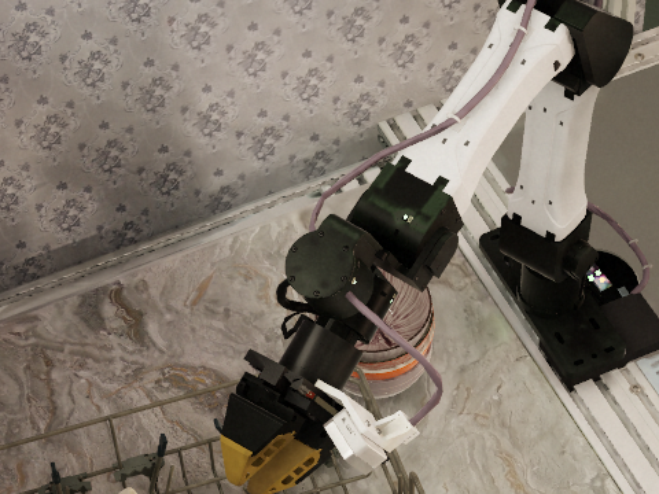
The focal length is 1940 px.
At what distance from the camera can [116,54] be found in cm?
194.3

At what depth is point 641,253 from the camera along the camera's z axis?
6.610 feet

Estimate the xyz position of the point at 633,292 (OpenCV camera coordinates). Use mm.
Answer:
(313, 47, 1997)

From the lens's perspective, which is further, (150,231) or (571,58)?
(150,231)

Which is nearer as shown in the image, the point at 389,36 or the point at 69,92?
the point at 69,92

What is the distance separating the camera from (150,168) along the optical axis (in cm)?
208.2

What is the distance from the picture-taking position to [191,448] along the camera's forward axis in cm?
182.4

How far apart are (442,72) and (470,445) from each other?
1.559ft

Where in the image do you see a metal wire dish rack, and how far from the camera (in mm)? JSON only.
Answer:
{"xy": [67, 486], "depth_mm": 1748}

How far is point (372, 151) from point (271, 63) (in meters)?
0.22

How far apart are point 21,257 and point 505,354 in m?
0.54

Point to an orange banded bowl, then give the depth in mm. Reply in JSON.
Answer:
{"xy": [405, 367], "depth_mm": 1869}

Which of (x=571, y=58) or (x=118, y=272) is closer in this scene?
(x=571, y=58)

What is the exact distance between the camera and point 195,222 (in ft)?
7.11

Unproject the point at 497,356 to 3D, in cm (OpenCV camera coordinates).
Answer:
(17.1, 11.1, 197.3)

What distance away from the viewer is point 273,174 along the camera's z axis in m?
2.17

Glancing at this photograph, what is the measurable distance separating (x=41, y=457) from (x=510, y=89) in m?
0.63

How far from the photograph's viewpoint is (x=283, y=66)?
2.06m

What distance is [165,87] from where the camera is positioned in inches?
78.98
